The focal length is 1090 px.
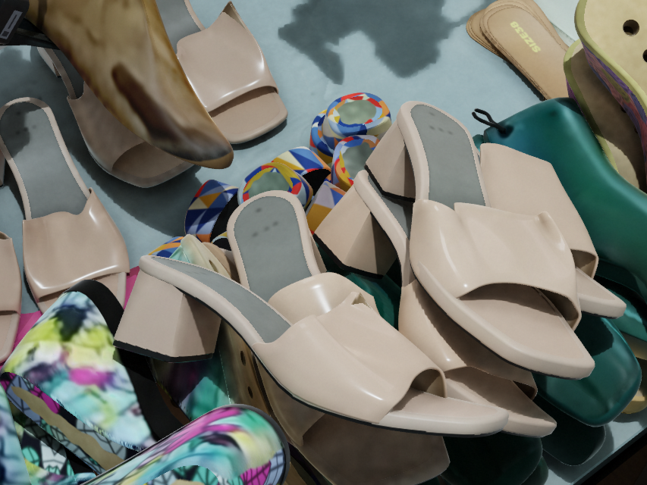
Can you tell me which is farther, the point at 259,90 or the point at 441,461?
the point at 259,90

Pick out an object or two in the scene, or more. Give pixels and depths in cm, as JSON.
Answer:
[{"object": "beige heeled mule", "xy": [164, 303], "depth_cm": 64.1}]

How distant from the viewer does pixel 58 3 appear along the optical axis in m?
0.898

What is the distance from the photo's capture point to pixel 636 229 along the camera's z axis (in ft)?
2.566

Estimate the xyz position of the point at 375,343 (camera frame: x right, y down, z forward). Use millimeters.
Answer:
(30, 58, 630)

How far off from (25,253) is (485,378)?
0.441 meters

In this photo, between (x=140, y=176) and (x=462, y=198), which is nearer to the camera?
(x=462, y=198)

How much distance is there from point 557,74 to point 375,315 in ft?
1.617

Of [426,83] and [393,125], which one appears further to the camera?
[426,83]

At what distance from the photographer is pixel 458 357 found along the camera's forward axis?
2.162ft

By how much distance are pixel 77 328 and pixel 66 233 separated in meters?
0.314

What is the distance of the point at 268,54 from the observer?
110.5cm

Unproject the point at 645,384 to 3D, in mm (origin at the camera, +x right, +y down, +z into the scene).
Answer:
(253, 112, 864)

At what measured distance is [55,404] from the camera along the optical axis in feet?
2.106

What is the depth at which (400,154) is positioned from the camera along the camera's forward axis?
74.9cm

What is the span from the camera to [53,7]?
900 mm

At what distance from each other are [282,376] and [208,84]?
514 mm

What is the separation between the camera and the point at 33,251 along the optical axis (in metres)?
0.950
